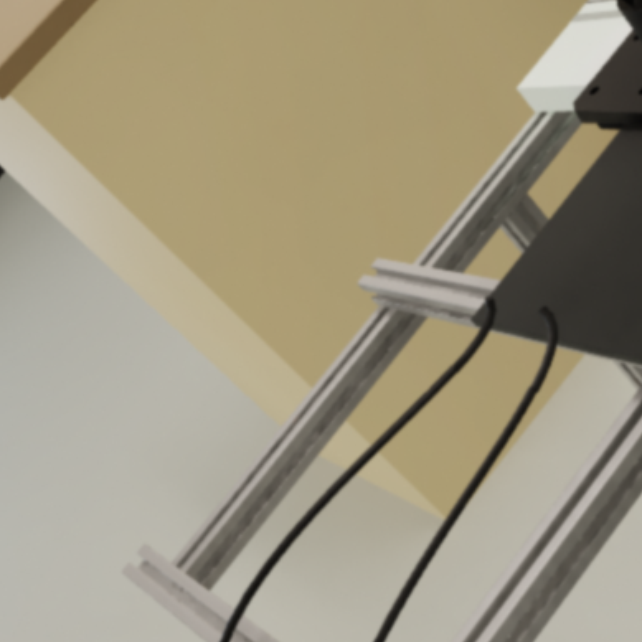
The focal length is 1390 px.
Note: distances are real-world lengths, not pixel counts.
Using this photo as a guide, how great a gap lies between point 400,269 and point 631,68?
0.544ft

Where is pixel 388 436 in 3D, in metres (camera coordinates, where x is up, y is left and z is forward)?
(-0.052, -0.031, 0.626)

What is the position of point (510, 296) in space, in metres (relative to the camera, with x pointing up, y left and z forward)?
(0.012, -0.092, 0.669)

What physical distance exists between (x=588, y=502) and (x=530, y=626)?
0.057 meters

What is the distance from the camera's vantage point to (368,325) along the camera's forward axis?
31.60 inches

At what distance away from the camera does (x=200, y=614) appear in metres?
0.685

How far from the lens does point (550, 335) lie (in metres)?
0.587

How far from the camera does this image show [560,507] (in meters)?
0.580

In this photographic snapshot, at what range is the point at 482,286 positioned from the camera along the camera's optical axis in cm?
70.5

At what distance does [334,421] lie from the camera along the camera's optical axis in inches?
30.88

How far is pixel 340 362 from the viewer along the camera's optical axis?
0.797 metres

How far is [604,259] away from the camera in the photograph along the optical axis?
2.086 feet

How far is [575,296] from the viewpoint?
63.2 cm

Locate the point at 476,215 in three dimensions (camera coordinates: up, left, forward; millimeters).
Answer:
(62, -91, 811)

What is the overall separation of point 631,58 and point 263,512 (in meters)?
0.316
